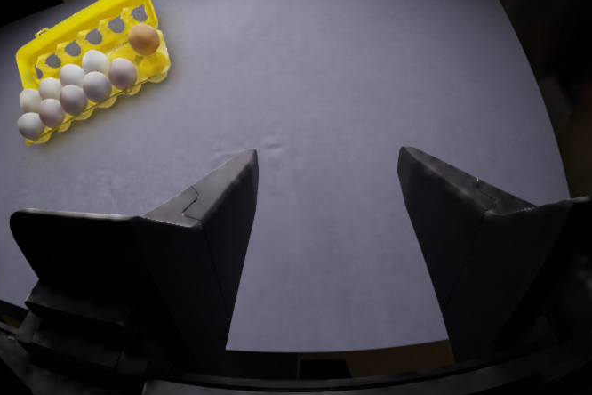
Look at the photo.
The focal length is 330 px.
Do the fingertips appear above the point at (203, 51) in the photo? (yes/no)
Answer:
No
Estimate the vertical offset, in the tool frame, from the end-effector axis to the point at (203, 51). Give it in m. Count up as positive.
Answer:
-0.024
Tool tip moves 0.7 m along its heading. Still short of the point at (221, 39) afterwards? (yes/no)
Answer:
No
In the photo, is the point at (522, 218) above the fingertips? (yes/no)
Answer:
No
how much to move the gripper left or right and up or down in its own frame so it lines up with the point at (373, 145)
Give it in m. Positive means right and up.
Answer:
[0.080, -0.113]
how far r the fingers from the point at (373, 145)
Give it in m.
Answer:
0.280
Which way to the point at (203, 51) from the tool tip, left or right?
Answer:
left
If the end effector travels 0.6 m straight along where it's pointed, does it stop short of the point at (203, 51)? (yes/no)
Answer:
No
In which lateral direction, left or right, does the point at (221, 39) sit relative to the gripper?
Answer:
left
